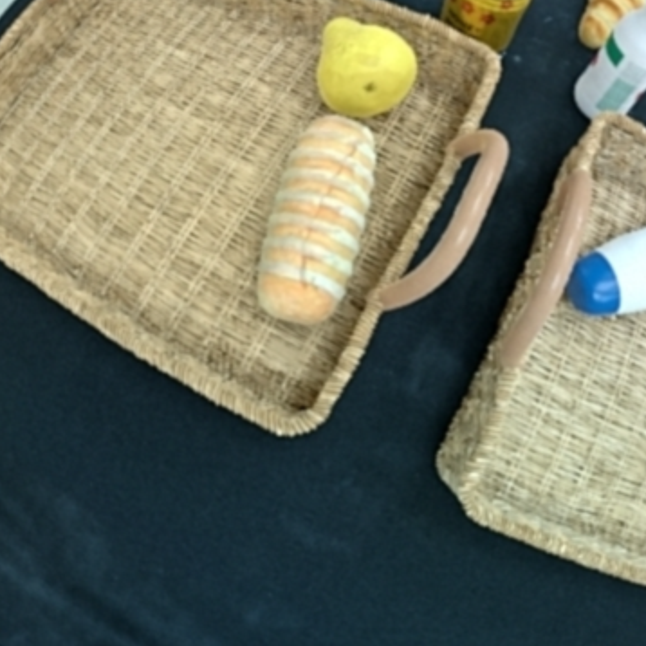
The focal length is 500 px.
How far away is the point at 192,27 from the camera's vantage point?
366 mm

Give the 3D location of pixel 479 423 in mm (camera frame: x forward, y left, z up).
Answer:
(266, -87, -57)

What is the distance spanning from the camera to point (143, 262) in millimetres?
335

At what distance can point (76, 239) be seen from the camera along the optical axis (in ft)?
1.103

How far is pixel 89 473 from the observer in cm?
31.6

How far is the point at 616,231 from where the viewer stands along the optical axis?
326 millimetres

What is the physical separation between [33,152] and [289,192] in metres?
0.238

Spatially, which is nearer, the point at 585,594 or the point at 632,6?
the point at 585,594

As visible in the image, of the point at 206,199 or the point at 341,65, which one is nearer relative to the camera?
the point at 341,65

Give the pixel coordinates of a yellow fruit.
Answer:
(369, 53)

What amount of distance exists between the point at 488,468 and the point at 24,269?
32.2cm

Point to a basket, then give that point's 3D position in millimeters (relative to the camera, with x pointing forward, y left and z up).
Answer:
(168,269), at (332, 108, 36)

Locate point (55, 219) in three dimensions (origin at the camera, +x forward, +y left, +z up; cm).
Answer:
(34.0, 20.9, 7.5)

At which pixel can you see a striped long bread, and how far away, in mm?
(336, 183), 289 mm

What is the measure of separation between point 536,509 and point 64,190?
415mm

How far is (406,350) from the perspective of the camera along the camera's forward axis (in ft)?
1.063

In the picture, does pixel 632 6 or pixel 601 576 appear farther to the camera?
pixel 632 6

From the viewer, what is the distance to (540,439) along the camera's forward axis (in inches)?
11.96

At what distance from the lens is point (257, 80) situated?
35.3 cm

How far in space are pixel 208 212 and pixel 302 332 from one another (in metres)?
0.108
